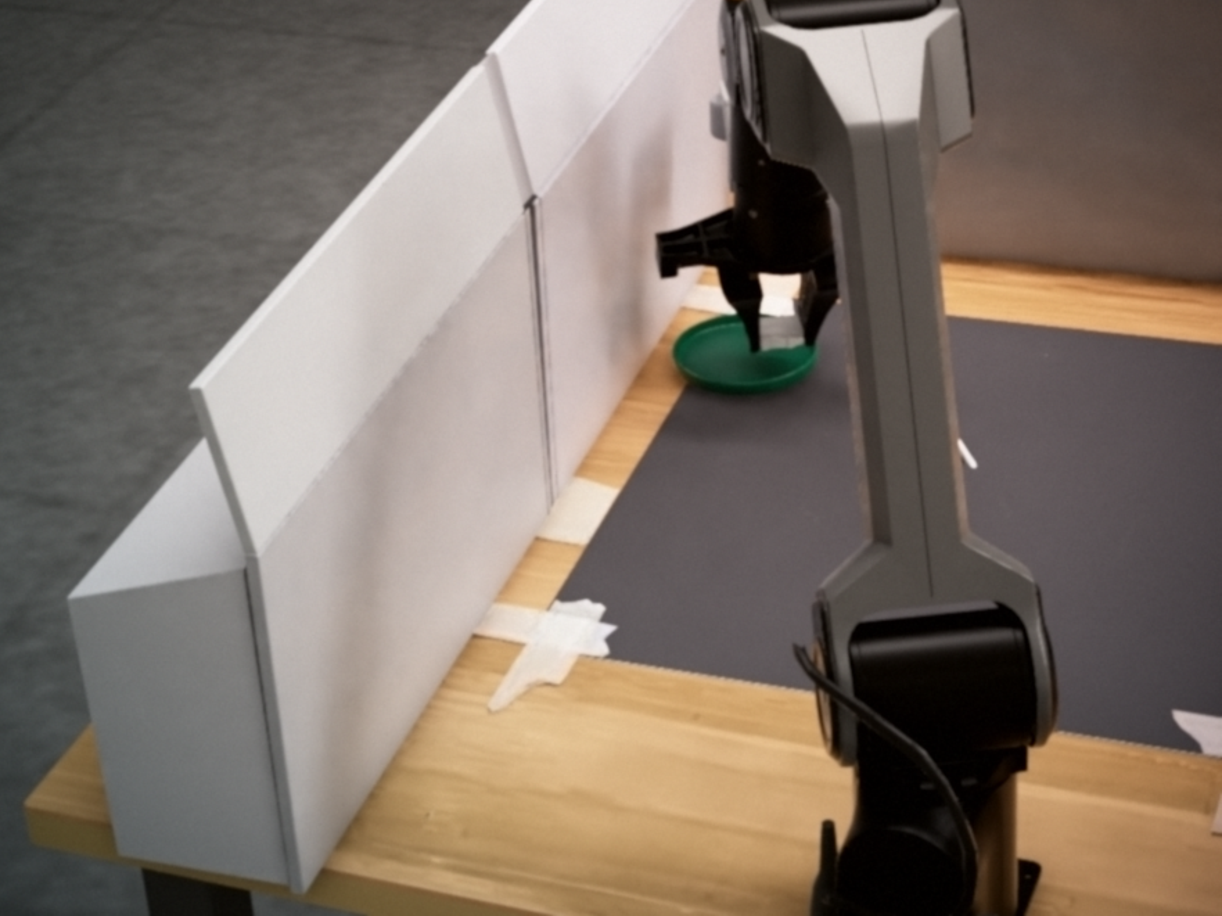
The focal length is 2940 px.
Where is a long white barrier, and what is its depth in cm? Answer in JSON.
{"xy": [370, 354], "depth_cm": 137.9}
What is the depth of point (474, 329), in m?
1.492
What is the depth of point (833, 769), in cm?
142.7
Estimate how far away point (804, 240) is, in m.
1.644
